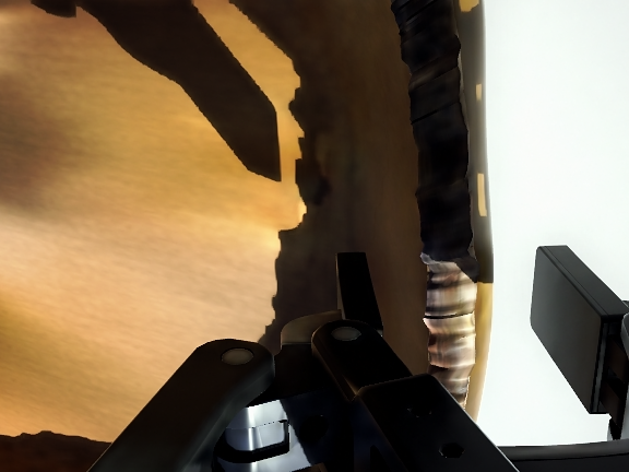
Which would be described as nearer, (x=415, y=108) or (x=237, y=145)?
(x=415, y=108)

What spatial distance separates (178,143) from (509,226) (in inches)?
3.82

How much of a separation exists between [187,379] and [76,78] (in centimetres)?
13.7

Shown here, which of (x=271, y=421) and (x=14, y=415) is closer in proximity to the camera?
(x=271, y=421)

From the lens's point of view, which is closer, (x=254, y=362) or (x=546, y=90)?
(x=254, y=362)

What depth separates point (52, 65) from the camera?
21.8 cm

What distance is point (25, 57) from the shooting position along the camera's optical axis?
0.724 feet

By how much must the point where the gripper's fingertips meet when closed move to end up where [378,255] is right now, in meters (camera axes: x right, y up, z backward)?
(-0.015, 0.007, -0.013)

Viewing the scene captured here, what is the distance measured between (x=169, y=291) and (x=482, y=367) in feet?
0.35

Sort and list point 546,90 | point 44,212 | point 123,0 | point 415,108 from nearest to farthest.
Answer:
1. point 415,108
2. point 546,90
3. point 123,0
4. point 44,212

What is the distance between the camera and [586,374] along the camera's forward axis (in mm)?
139

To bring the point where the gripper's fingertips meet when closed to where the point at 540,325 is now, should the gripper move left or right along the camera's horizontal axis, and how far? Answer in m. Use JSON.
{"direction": "right", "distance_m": 0.021}

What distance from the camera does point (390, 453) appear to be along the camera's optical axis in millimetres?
90

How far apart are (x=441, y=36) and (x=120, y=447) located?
89 millimetres

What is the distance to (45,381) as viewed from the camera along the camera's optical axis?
0.27m

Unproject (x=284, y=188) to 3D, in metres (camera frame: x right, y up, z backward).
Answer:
(-0.008, 0.013, -0.200)

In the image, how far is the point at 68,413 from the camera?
0.27 metres

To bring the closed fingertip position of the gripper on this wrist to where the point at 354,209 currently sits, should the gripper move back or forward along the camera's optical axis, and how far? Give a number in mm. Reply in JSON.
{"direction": "forward", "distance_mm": 20}

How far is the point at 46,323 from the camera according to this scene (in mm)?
255

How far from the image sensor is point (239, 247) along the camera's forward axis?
0.21m

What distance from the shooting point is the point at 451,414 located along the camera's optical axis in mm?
93

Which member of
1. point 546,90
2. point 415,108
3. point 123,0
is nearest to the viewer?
point 415,108

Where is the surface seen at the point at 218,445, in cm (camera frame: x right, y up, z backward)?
(-1.6, -3.5, -12.1)

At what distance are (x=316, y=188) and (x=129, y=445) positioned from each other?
0.366 ft

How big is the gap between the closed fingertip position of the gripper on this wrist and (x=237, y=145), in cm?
7.2

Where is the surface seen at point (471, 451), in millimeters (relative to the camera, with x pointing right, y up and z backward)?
(19, -26, -86)

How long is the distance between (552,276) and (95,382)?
169mm
